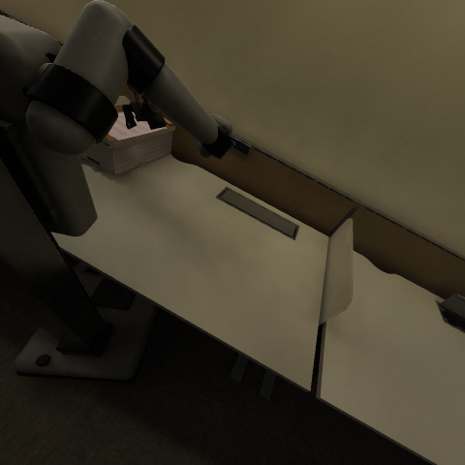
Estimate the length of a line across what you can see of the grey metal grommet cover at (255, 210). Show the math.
Actual size ≈ 45.3 cm
Edges: (224, 193), (293, 231)
Size in pixels = sqrt((293 - 224)^2 + (231 - 193)^2) = 79 px
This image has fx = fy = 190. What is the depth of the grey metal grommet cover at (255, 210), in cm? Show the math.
Distance from the camera = focal length * actual size / size in pixels = 190 * 45.3 / 79 = 108.9 cm
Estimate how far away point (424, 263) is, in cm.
109.6
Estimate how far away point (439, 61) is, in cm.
68.7
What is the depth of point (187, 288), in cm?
69.1
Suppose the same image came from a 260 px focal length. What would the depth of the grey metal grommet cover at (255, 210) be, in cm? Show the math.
Distance from the camera = focal length * actual size / size in pixels = 260 * 45.3 / 79 = 149.1 cm
